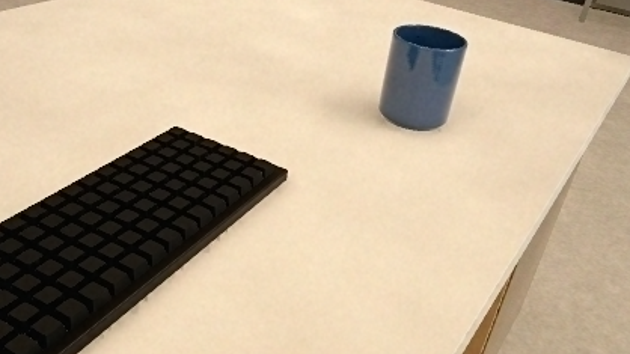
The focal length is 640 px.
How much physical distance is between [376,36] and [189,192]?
54.5 cm

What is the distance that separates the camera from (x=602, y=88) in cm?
90.1

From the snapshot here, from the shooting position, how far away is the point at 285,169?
0.580 meters

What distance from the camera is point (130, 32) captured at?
86.4cm

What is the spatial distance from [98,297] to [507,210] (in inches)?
14.58

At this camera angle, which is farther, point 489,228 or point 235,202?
point 489,228

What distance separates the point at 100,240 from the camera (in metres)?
0.447

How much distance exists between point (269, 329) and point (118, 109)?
0.345 metres

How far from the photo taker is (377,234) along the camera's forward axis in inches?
21.06

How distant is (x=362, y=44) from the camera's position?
93.6cm

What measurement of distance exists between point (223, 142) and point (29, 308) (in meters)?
0.289

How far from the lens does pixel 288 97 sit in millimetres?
747

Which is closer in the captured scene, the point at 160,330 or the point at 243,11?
the point at 160,330

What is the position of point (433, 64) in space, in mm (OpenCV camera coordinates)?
(121, -116, 667)

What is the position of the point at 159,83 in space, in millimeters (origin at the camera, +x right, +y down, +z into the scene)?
(-180, -108, 734)

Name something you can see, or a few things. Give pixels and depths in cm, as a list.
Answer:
- blue mug (406, 97): 69.1 cm

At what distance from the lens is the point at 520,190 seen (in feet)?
2.063

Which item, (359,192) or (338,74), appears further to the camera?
(338,74)
